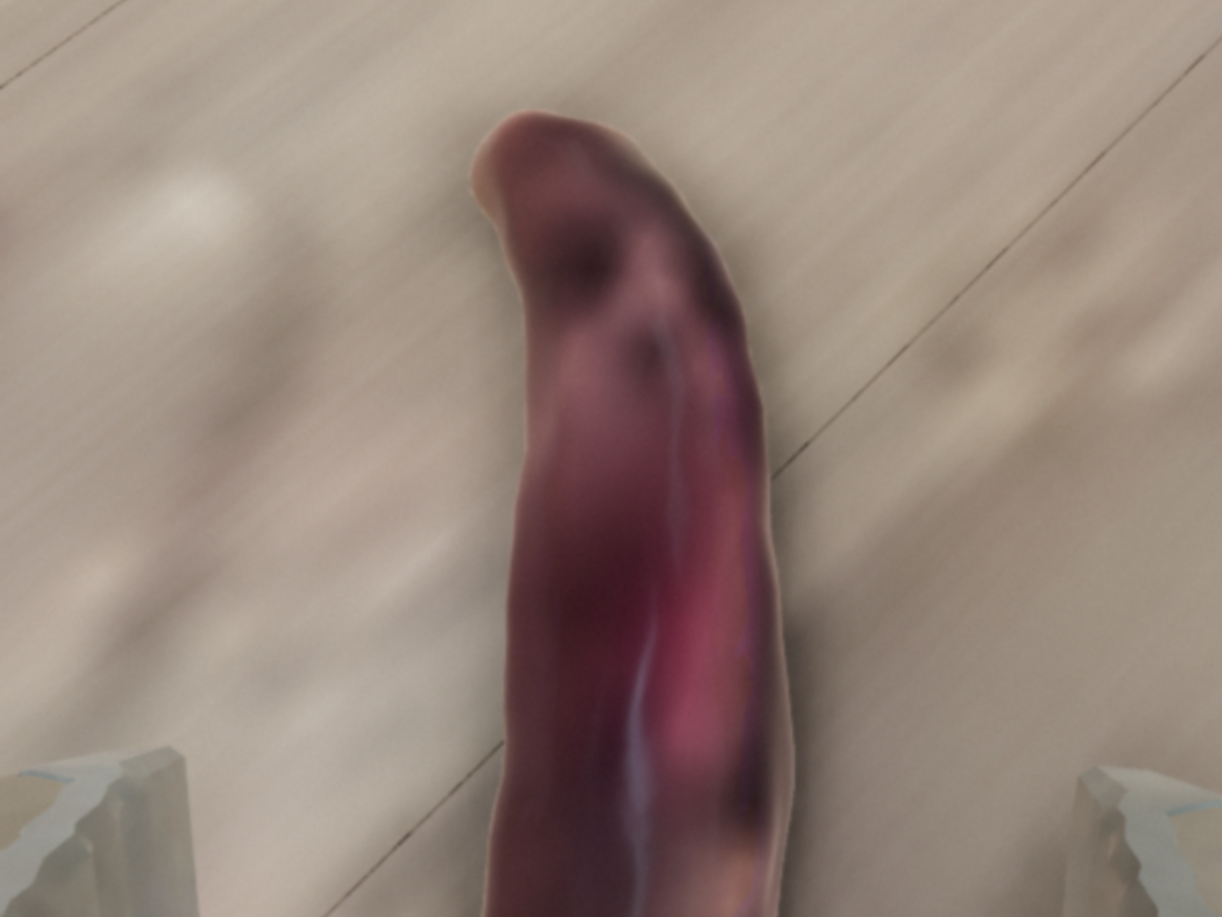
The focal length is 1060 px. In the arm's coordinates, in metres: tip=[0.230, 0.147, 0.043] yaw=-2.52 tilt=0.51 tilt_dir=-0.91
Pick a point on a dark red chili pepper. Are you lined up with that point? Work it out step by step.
Dark red chili pepper: pixel (614, 428)
Going straight down, the gripper lands at: (632, 840)
Error right in the picture ≈ -0.003 m
Error up in the picture ≈ 0.049 m
Picture right, in the arm's axes = (cos(yaw), sin(yaw)) = (cos(-2.52), sin(-2.52)) = (-0.813, -0.582)
Picture up, in the arm's axes = (-sin(yaw), cos(yaw)) = (0.582, -0.813)
Move = error right × picture right + error up × picture up = -0.003 × (-0.813, -0.582) + 0.049 × (0.582, -0.813) = (0.031, -0.038) m
Goal = tip + move = (0.230, 0.147) + (0.031, -0.038) = (0.261, 0.109) m
Length of the move = √(0.031² + (-0.038)²) = 0.049 m
Lined up (within 0.02 m)? 0.049 ≥ 0.02, so no
